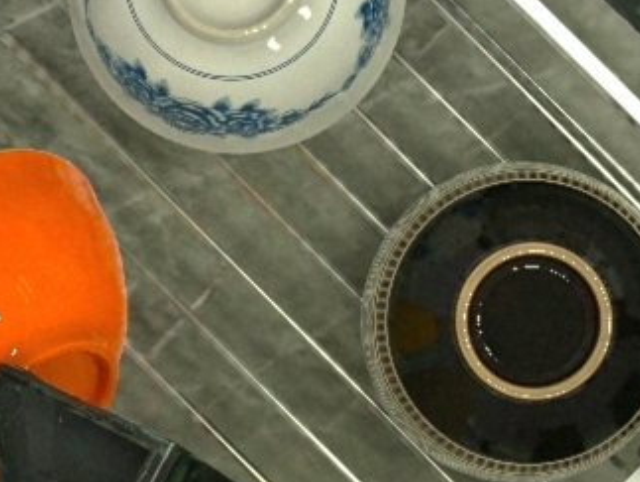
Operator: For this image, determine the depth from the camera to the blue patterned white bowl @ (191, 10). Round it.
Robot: The depth is 1.02 m.
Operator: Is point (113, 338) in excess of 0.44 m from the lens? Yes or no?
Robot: Yes.
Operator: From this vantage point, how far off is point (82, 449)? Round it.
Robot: Estimated at 0.87 m.
